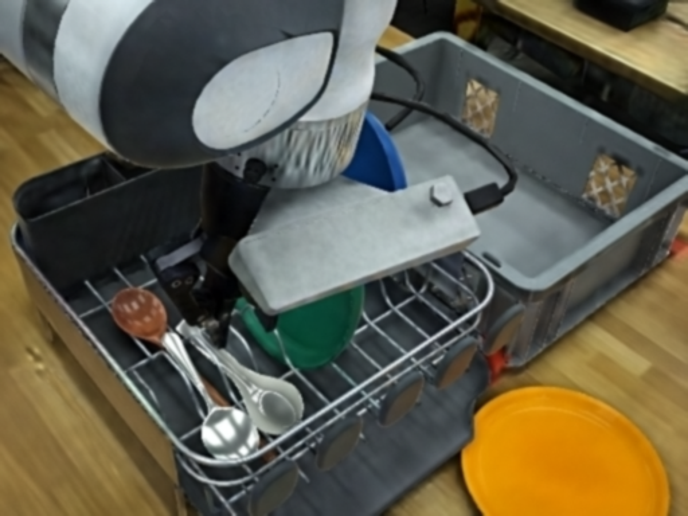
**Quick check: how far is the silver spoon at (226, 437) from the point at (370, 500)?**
~5.0 inches

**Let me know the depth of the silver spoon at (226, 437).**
~25.5 inches

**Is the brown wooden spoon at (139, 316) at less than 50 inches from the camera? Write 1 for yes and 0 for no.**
1

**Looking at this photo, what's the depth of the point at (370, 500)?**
~25.6 inches

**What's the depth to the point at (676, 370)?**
~31.4 inches

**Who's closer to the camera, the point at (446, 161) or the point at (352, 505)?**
the point at (352, 505)

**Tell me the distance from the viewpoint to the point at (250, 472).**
~24.6 inches

